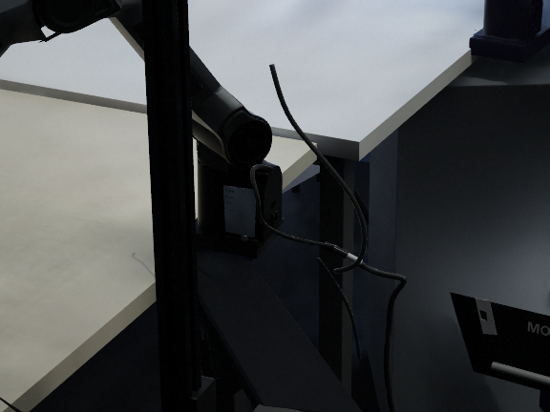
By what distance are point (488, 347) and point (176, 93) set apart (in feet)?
4.380

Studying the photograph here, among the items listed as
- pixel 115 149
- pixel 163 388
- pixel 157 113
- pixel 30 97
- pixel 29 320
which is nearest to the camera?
pixel 157 113

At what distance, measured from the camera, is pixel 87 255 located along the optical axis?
173.3cm

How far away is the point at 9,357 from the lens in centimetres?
151.7

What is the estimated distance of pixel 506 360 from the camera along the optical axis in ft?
8.205

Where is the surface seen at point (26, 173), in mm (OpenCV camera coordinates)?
(-331, -44, 1961)

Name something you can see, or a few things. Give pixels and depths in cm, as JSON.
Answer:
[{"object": "black wire", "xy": [300, 240], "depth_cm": 166.6}]

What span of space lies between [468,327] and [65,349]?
44.15 inches

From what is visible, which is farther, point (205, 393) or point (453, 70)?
point (453, 70)

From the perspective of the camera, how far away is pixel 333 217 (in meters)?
2.135

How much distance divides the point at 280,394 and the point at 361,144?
537 mm

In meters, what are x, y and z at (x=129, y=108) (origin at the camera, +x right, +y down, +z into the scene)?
(-0.216, -0.145, 2.177)

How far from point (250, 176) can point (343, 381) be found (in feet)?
2.399

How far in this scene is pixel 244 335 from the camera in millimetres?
1631

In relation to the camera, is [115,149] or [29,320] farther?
[115,149]

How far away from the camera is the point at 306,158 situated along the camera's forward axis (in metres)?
2.026

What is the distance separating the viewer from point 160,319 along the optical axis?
140.0cm

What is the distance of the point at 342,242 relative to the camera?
7.036ft
